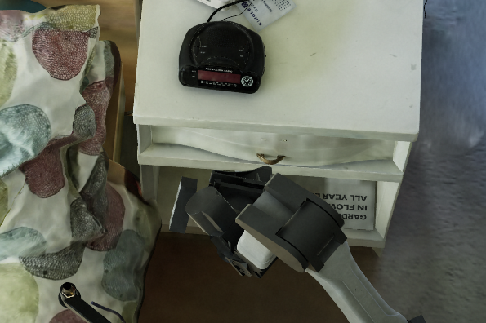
At what distance from the camera does the black alarm clock located at column 237, row 46 appear? Use metres. No need to be exact. Leave out the unit.
3.5

Before I pick it up, is the black alarm clock located at column 237, row 46 wider than 0.083 meters?
yes

